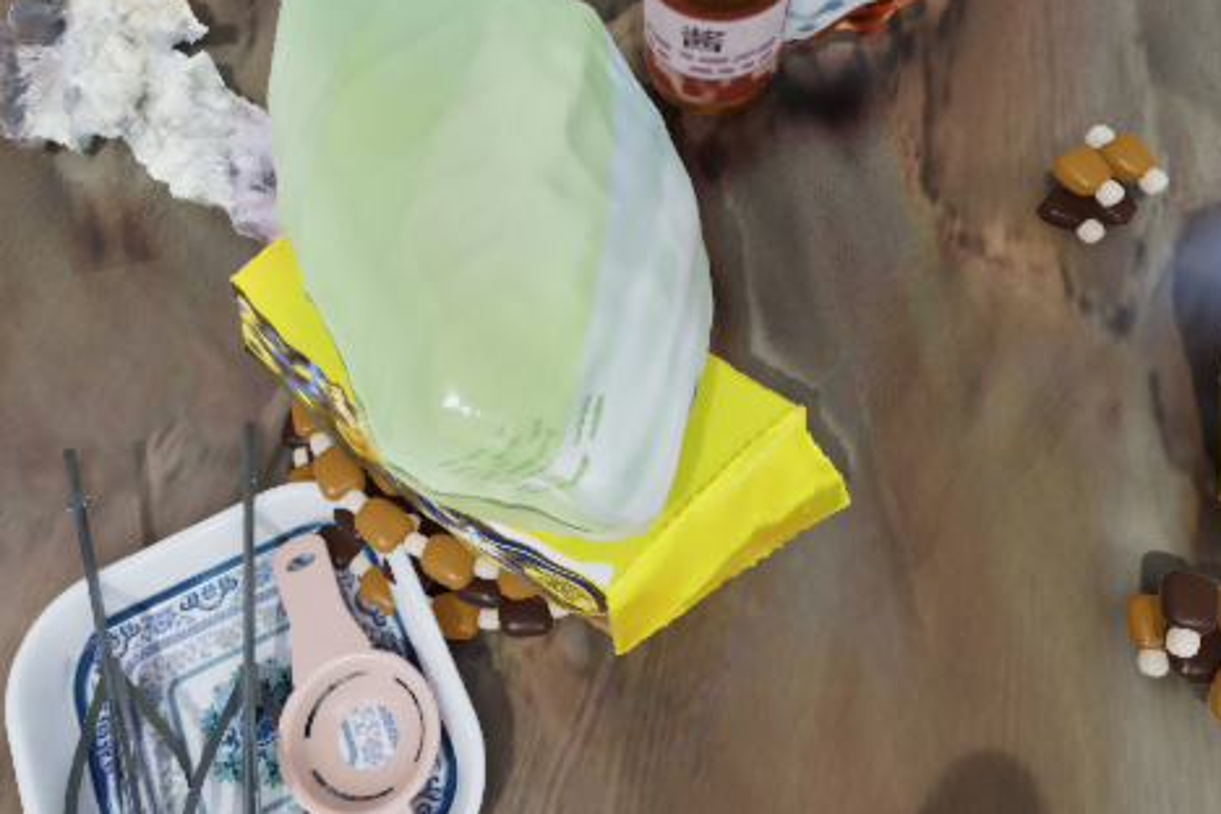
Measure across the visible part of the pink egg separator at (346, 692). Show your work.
Physical size: about 5.0 cm
Opposite edges: (289, 694), (429, 690)
Apparent size = sqrt((429 - 289)^2 + (694 - 690)^2) = 140 px
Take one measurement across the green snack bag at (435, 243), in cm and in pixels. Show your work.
Physical size: about 11.9 cm
Opposite edges: (290, 243), (703, 243)
Apparent size = 703 - 290 = 413 px
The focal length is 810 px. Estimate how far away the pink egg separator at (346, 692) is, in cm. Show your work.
Distance = focal length * physical size / apparent size = 810 * 5.0 / 140 = 28.9 cm
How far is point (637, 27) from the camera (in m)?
0.413
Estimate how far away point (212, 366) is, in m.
0.358
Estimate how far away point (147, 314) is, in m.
0.371
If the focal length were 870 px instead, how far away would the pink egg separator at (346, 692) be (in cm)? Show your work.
Distance = focal length * physical size / apparent size = 870 * 5.0 / 140 = 31.1 cm
